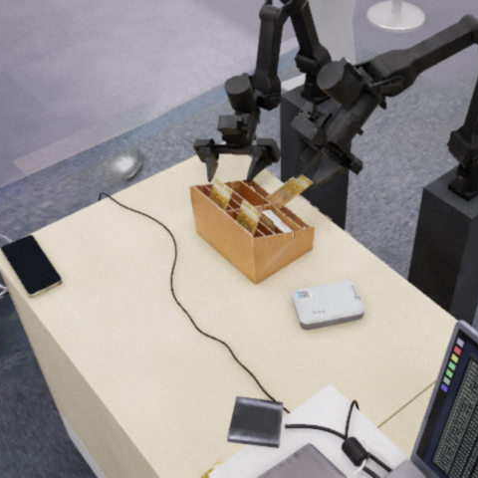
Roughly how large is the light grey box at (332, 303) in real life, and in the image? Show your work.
Real span ≈ 12.8 cm
Edge pixels: (294, 311), (360, 298)
Span in the image = √((360 − 294)² + (311 − 298)²) = 67 px
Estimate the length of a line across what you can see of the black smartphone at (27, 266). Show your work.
Real span ≈ 6.9 cm
Edge pixels: (15, 274), (46, 256)
Span in the image = √((46 − 15)² + (274 − 256)²) = 36 px
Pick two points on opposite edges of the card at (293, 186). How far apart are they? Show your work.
Real span ≈ 8.5 cm
Edge pixels: (272, 203), (306, 177)
Span in the image = √((306 − 272)² + (203 − 177)²) = 43 px
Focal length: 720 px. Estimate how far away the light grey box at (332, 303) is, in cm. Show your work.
Depth = focal length × real span ÷ span in the image = 720 × 12.8 ÷ 67 = 137.6 cm
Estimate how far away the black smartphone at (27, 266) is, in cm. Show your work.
Depth = focal length × real span ÷ span in the image = 720 × 6.9 ÷ 36 = 138.0 cm
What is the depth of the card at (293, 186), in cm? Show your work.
Depth = focal length × real span ÷ span in the image = 720 × 8.5 ÷ 43 = 142.3 cm
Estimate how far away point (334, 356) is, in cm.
131.0
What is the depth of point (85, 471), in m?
1.921
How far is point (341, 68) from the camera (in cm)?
125.9
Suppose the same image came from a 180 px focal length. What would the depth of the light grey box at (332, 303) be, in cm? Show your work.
Depth = focal length × real span ÷ span in the image = 180 × 12.8 ÷ 67 = 34.4 cm
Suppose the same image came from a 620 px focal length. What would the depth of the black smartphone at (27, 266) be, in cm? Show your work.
Depth = focal length × real span ÷ span in the image = 620 × 6.9 ÷ 36 = 118.8 cm
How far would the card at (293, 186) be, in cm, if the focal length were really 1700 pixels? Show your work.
Depth = focal length × real span ÷ span in the image = 1700 × 8.5 ÷ 43 = 336.0 cm
